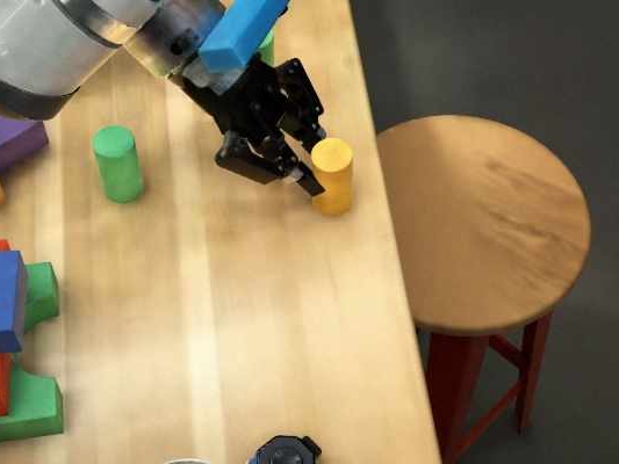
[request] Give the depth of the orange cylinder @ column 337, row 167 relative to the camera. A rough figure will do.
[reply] 103 cm
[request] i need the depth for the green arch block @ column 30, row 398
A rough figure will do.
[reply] 94 cm
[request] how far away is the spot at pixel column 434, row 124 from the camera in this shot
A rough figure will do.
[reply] 160 cm
